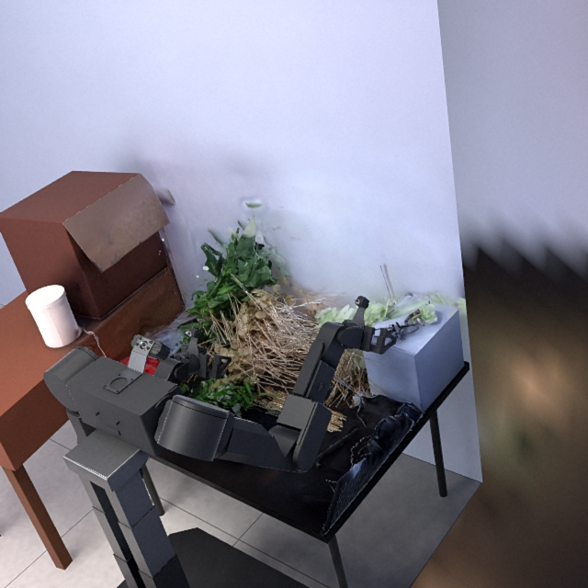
Estimate how far from the lens the white cylinder at pixel <60, 319> is.
A: 1.44 m
B: 0.84 m
C: 2.45 m
C
Order the cardboard carton at pixel <107, 219> and the spot at <59, 455> by distance to the camera: which is closest?
A: the spot at <59, 455>
B: the cardboard carton at pixel <107, 219>
B
quick q: the spot at <440, 452> under 1.2 m from the cam?
A: Yes
B: No
B
depth from camera for the spot at <439, 477>
A: 4.11 m
B: 2.52 m
C: 6.70 m
D: 10.92 m
B
What's the distance from my viewpoint to the spot at <344, 560>?
A: 2.43 m
B: 6.98 m
C: 3.45 m
D: 4.91 m
A
Can you tell how far the spot at <108, 581> is from the camera?
A: 5.12 m
B: 2.55 m
C: 10.27 m
B
